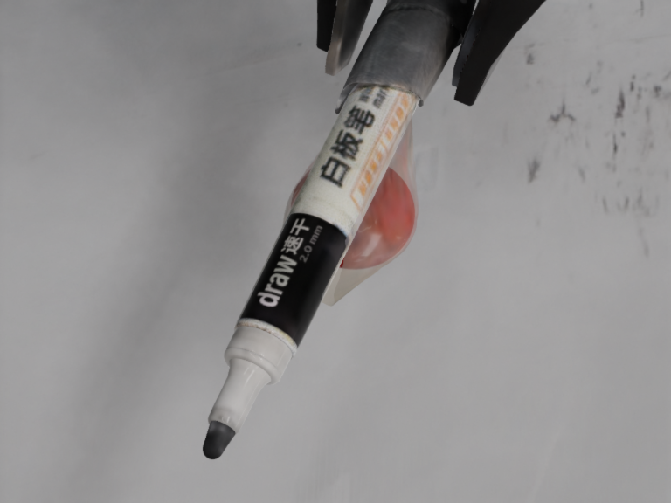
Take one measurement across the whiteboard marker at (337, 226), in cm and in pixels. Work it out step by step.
True span ≈ 2.8 cm
Endpoints: (287, 202), (398, 256)
Span in the image = √((398 − 287)² + (256 − 202)²) = 123 px
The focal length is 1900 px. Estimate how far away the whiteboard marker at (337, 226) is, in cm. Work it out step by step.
Distance from the camera = focal length × true span / span in the image = 1900 × 2.8 / 123 = 43.3 cm
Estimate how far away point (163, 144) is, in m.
0.564
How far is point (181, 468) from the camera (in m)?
0.503
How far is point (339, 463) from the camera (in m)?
0.490
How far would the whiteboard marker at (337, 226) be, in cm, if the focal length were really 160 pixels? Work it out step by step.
Distance from the camera = focal length × true span / span in the image = 160 × 2.8 / 123 = 3.6 cm
